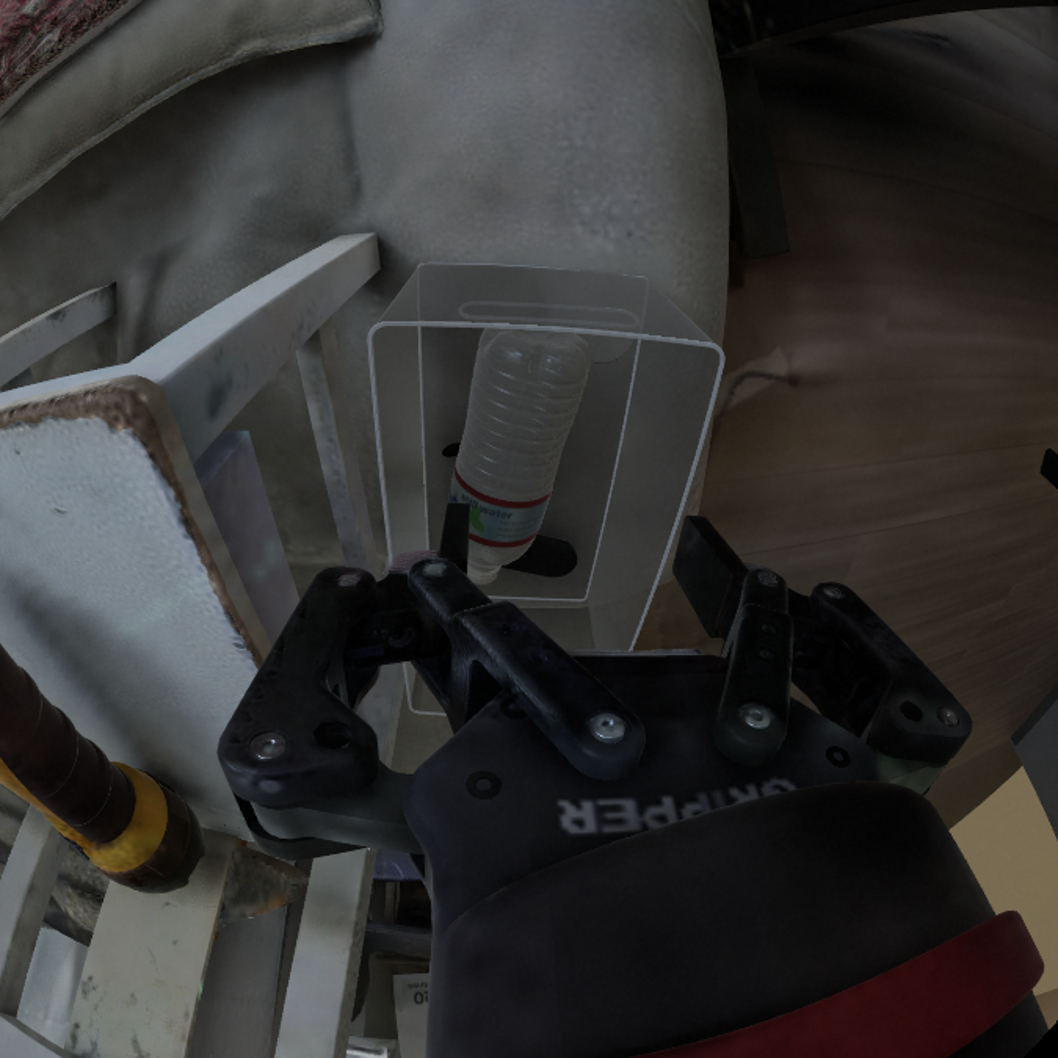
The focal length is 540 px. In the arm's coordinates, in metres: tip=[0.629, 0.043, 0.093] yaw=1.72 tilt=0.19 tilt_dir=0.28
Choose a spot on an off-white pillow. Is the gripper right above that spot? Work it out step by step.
Off-white pillow: pixel (201, 33)
Going straight down, the gripper lands at: (531, 377)
Error right in the image ≈ -0.196 m
Error up in the image ≈ 0.207 m
Image right, in the arm's axes = (cos(yaw), sin(yaw)) = (cos(1.72), sin(1.72)) = (-0.149, 0.989)
Image up, in the arm's axes = (-sin(yaw), cos(yaw)) = (-0.989, -0.149)
Move = error right · image right + error up · image up = -0.196 · (-0.149, 0.989) + 0.207 · (-0.989, -0.149) = (-0.176, -0.225) m
Target = tip + move = (0.629, 0.043) + (-0.176, -0.225) = (0.453, -0.182) m
Distance to move = √((-0.176)² + (-0.225)²) = 0.286 m
Lined up (within 0.02 m)? 0.286 ≥ 0.02, so no
